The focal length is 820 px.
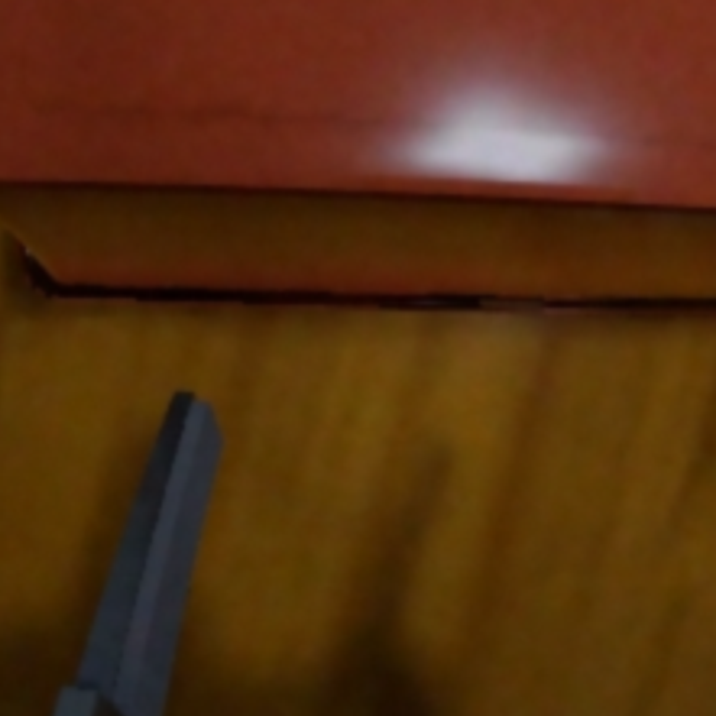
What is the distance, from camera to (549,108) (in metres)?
0.132

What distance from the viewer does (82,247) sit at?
0.617ft

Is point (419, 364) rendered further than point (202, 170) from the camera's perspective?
Yes

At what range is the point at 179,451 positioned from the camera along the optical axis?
0.429 feet

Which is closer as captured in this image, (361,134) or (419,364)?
(361,134)

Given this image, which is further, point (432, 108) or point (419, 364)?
point (419, 364)

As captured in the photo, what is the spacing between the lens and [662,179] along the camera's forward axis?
5.29 inches

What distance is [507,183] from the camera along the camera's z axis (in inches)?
5.23

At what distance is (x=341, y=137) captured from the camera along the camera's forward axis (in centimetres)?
13.1

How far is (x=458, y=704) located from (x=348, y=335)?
13.8cm

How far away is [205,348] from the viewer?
10.48 inches

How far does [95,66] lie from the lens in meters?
0.127

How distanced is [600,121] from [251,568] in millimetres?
194

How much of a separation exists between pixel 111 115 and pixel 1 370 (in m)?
0.163

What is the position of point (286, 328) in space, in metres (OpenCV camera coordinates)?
(-0.023, -0.009, 0.267)

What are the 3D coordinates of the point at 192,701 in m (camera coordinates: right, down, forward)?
(-0.061, 0.121, 0.272)

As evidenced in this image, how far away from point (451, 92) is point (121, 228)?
0.074m

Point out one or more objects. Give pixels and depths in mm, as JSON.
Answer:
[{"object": "red plastic bin", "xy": [639, 21], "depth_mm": 133}]
